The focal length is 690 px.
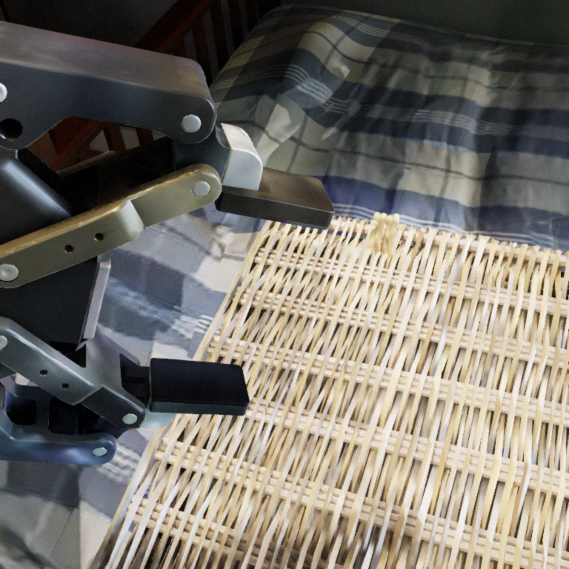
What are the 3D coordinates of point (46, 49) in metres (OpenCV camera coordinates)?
(-0.058, -0.057, 0.168)

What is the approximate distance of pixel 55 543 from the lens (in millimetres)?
835

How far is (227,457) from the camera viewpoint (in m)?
0.410

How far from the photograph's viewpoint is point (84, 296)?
205 millimetres

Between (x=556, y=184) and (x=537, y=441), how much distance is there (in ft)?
3.086

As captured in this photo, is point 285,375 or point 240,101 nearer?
point 285,375

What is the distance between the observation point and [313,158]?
1.339 meters

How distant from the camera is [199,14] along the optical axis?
5.062 ft

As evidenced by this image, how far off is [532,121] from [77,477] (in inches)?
42.39

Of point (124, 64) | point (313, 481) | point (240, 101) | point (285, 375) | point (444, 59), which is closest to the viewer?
point (124, 64)

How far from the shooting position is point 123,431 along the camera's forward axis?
252 millimetres

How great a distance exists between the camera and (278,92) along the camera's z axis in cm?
139.4

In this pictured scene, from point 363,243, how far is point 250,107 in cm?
93.9

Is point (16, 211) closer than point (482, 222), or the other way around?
point (16, 211)

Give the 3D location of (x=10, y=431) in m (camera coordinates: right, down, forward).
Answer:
(-0.093, 0.050, 0.233)

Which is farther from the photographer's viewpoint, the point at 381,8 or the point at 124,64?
the point at 381,8

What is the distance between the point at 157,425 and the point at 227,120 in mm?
1214

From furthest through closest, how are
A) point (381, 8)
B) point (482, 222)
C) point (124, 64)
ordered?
point (381, 8) → point (482, 222) → point (124, 64)

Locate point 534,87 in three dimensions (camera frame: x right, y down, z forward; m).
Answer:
(0.532, -0.420, 1.466)

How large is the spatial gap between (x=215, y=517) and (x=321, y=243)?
0.212m

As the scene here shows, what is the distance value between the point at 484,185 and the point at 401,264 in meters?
0.829

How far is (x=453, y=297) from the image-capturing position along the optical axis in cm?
48.6

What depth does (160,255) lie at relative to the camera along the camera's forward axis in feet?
3.900
